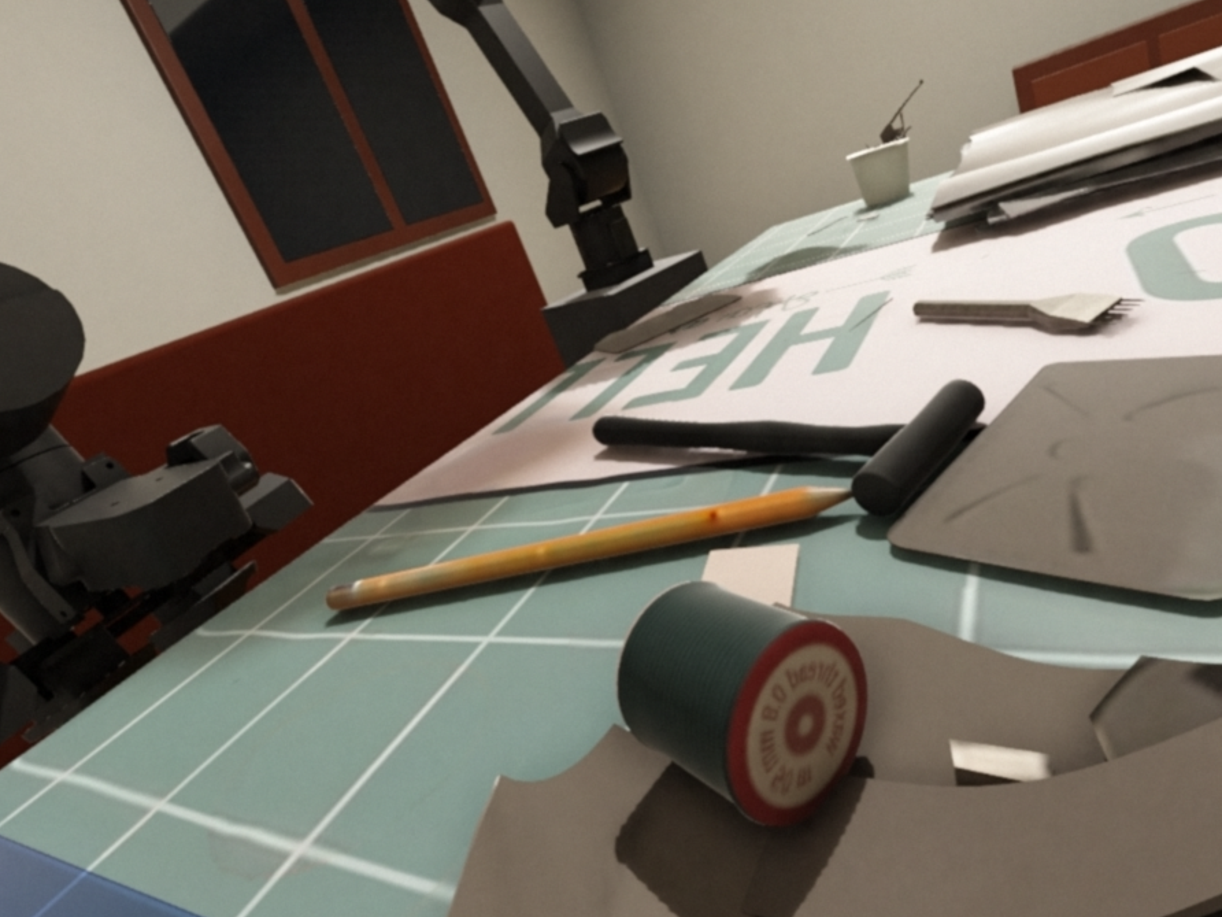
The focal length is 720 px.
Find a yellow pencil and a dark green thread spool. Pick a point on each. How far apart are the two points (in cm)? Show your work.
Yellow pencil: pixel (474, 573), depth ≈ 20.5 cm
Dark green thread spool: pixel (697, 650), depth ≈ 9.7 cm
Offset across the image ≈ 5.9 cm
Depth offset = 20.5 - 9.7 = 10.8 cm
Straight-line distance = √(offset across the image² + depth offset²) = √(5.9² + 10.8²) = 12.3 cm
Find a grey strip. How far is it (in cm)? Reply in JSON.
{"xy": [1119, 854], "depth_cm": 6.9}
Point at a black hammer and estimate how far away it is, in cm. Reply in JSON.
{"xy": [896, 461], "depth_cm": 16.4}
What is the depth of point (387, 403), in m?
1.319
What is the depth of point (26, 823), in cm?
17.8
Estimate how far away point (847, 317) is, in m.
0.334
